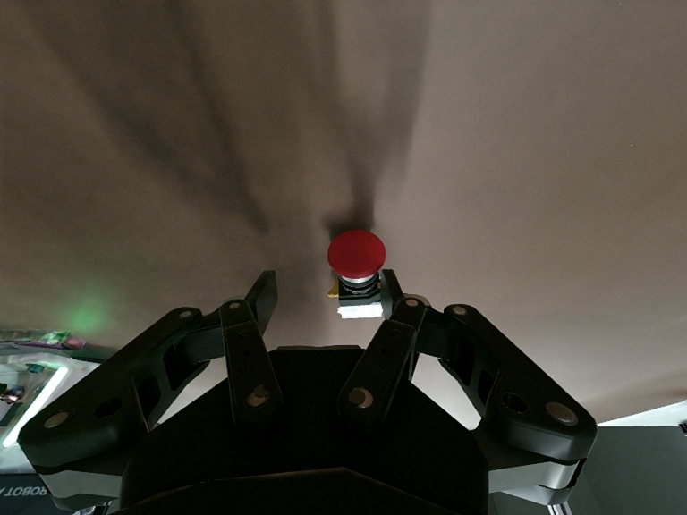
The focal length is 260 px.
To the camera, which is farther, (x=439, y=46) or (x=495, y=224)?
(x=495, y=224)

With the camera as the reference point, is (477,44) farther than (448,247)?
No

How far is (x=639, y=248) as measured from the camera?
203 millimetres

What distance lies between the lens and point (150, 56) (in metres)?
0.109

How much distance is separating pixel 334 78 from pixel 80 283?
27.5 cm

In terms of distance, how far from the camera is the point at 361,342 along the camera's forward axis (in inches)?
13.28

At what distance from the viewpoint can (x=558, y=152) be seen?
14.3 centimetres

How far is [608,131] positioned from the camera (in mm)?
134

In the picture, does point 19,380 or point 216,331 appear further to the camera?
point 19,380

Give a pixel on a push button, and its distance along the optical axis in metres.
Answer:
(352, 268), 0.162 metres

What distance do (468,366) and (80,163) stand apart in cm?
22.2

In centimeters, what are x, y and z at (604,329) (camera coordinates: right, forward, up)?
(30.9, 31.3, -8.5)

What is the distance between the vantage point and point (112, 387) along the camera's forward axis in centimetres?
7.4

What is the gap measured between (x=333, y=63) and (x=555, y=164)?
0.432ft

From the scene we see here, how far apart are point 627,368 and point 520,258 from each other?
0.424 m

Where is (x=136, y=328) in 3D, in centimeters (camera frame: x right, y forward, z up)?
(-23.6, 30.1, -8.1)

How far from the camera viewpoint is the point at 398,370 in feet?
0.245

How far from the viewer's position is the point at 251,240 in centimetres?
19.2
